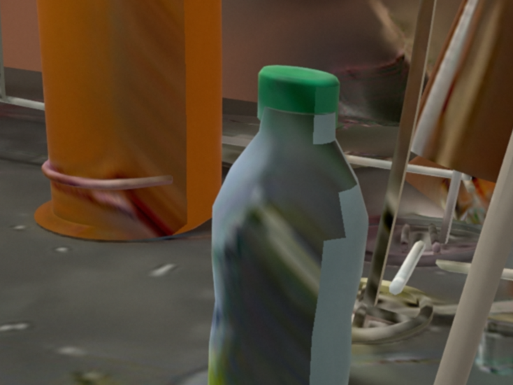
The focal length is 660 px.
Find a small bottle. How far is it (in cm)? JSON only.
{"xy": [271, 224], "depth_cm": 22.5}
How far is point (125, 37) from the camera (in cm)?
38.9
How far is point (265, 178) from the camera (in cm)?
22.7
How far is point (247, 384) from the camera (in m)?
0.252
